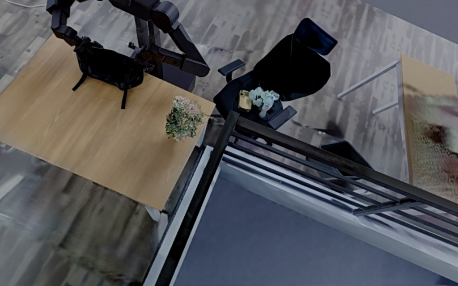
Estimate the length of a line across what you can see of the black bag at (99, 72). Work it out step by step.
True span ≈ 36.9 cm
Endpoints: (78, 63), (134, 87)
Span in pixels = √((134 − 78)² + (87 − 63)²) = 61 px
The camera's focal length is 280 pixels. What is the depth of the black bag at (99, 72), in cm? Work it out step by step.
Depth = focal length × true span / span in pixels = 280 × 36.9 / 61 = 169.4 cm
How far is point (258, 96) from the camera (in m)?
2.450
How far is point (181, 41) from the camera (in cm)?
165.5
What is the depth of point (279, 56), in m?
2.343
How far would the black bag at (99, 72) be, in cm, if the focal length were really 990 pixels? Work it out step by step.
Depth = focal length × true span / span in pixels = 990 × 36.9 / 61 = 598.9 cm
